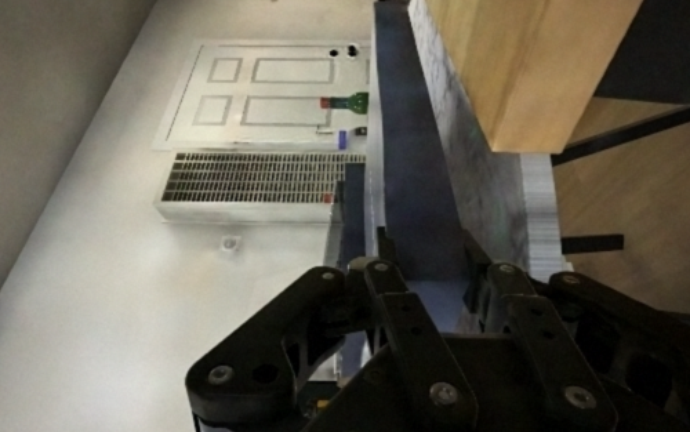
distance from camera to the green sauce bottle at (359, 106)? 78 cm
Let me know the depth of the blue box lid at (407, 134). 20 cm
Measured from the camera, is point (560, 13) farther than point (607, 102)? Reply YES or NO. NO
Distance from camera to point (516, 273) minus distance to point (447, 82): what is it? -28 cm
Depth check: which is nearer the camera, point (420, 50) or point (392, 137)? point (392, 137)
